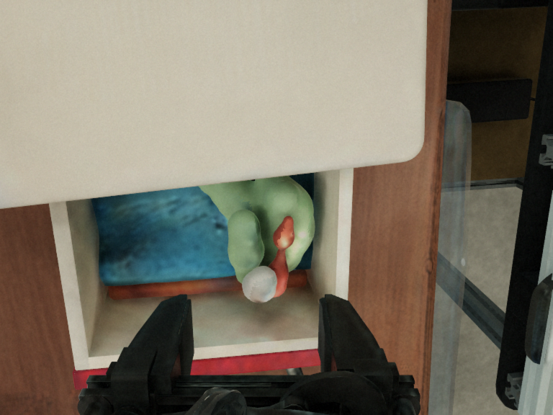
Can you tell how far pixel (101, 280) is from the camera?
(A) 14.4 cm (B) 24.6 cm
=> B
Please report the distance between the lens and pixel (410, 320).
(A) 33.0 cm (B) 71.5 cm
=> A
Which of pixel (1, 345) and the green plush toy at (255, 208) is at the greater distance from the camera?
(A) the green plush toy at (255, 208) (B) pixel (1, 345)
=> B
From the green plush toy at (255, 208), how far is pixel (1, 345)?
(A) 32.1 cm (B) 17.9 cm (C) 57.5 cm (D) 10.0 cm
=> B
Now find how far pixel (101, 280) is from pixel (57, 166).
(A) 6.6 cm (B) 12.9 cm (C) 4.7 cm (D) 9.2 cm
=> D
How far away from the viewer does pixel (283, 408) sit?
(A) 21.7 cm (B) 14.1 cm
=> B
